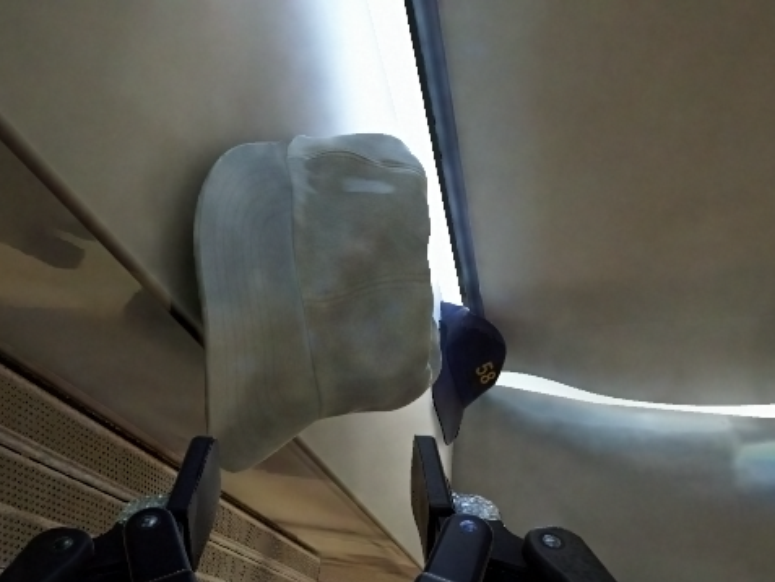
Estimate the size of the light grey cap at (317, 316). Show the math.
Actual size ≈ 17.0 cm
Edge pixels: (302, 134), (326, 419)
Size in pixels = √((326 − 302)² + (419 − 134)²) = 286 px
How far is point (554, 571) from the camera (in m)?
0.117
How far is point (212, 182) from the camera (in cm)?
22.7
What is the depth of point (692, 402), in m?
0.890
